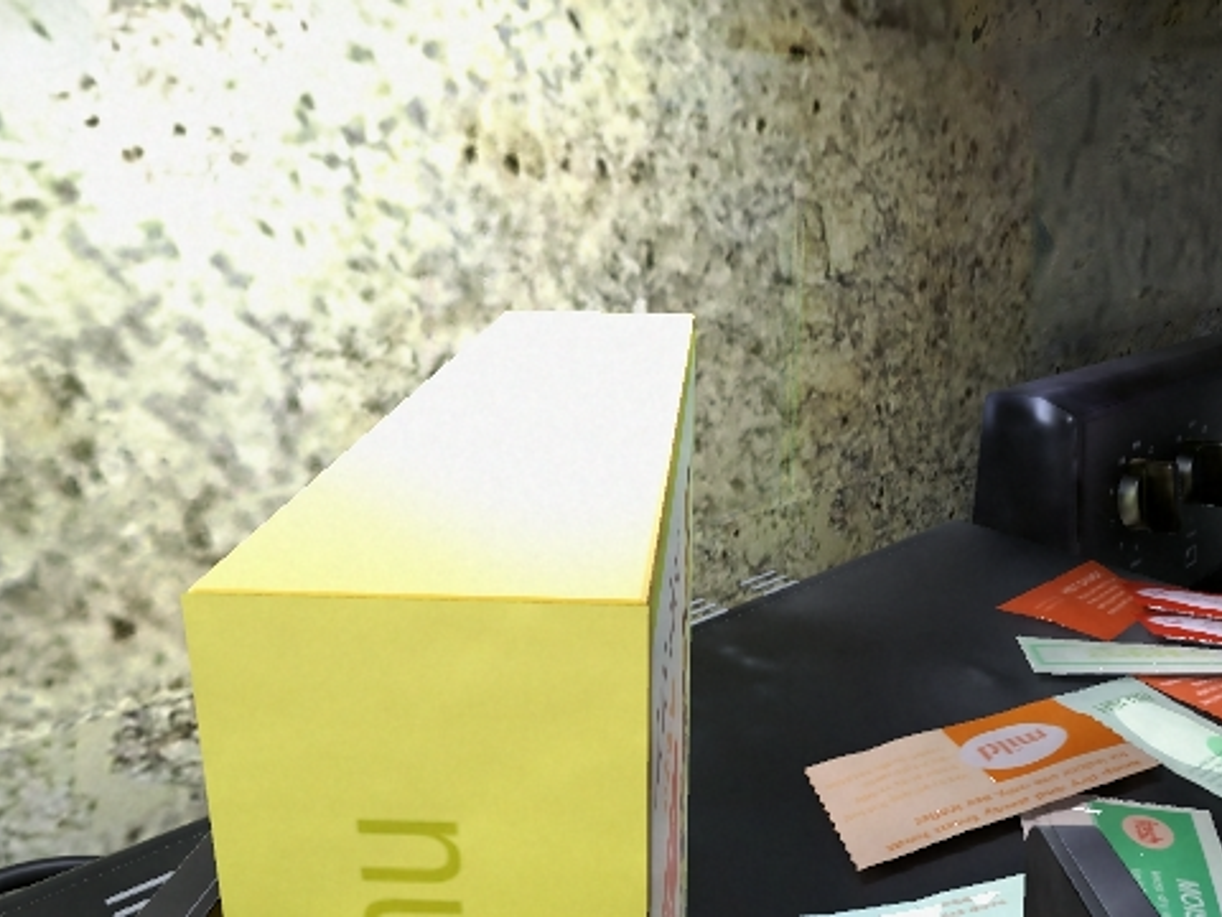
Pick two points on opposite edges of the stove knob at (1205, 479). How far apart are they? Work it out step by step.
Actual size: about 4.1 cm
Opposite edges: (1205, 438), (1205, 503)
Size in the image = 503 - 438 = 65 px
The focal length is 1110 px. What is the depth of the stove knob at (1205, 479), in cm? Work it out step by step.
Distance from the camera = focal length * actual size / size in the image = 1110 * 4.1 / 65 = 70.0 cm
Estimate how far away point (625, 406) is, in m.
0.145
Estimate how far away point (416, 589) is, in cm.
8.7
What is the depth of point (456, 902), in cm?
9.4
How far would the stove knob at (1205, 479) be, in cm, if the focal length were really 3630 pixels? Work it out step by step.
Distance from the camera = focal length * actual size / size in the image = 3630 * 4.1 / 65 = 229.0 cm
